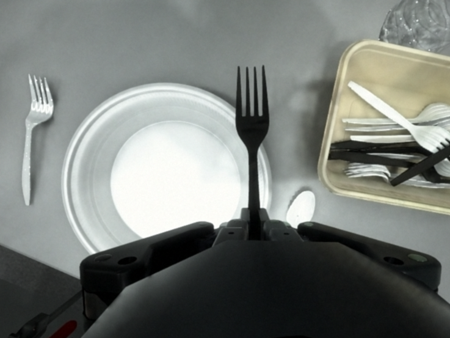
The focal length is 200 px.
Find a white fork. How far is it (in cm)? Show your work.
Pixel: (429, 133)
Endpoints: (354, 92), (447, 146)
Span in pixels = √((447 − 354)² + (146 − 92)²) = 108 px
True span ≈ 11.4 cm
Depth = focal length × true span / span in pixels = 200 × 11.4 / 108 = 21.1 cm
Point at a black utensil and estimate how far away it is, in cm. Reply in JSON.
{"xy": [375, 158], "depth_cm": 23.6}
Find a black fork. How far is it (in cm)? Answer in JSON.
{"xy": [245, 126], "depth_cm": 16.7}
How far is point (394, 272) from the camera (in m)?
0.031
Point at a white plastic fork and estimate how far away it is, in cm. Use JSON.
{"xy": [428, 112], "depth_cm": 23.9}
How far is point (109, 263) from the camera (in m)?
0.070
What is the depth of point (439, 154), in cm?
22.2
